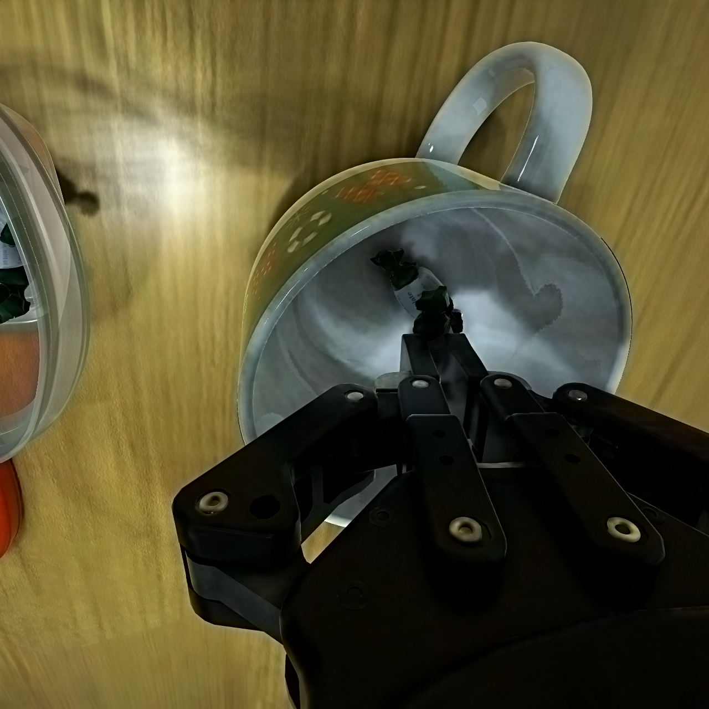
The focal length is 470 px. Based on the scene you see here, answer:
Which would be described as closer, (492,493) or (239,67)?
(492,493)

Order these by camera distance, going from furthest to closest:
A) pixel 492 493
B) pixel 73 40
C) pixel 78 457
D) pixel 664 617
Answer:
1. pixel 78 457
2. pixel 73 40
3. pixel 492 493
4. pixel 664 617

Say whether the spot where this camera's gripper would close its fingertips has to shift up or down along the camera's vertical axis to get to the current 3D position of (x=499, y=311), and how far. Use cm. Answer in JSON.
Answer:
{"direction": "up", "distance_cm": 2.0}

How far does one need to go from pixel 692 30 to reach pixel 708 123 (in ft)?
0.13

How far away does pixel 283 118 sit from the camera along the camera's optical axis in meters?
0.17

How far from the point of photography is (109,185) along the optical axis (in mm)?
171

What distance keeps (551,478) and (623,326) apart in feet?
0.24

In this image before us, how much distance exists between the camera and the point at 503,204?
0.11m

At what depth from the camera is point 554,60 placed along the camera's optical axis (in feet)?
0.38

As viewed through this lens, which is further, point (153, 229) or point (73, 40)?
point (153, 229)

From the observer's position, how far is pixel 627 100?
191mm

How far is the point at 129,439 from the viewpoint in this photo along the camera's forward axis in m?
0.23

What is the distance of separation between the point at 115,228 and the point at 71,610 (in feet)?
0.82

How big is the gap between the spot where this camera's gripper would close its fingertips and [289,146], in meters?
0.10

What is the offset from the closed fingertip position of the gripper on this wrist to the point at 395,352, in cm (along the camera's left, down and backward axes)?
(0.9, -0.2, -5.0)

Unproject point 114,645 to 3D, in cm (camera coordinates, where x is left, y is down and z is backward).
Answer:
(16.4, 19.9, -31.8)

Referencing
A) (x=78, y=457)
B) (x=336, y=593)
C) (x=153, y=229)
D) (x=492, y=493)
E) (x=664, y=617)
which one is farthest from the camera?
(x=78, y=457)

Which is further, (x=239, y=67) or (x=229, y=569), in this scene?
(x=239, y=67)

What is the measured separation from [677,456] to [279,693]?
1.374 ft

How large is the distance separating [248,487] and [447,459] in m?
0.04

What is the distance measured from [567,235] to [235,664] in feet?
1.27

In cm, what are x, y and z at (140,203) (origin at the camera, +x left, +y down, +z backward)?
(8.1, -5.7, -17.7)

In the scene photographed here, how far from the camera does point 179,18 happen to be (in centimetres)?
15.0

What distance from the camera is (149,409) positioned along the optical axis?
225 mm

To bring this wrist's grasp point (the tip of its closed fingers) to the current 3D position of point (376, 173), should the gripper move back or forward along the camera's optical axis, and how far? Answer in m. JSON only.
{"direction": "back", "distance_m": 0.037}

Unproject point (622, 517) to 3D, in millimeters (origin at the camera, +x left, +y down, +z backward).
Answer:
(-45, 27, -78)

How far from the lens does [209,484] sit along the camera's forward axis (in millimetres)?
90
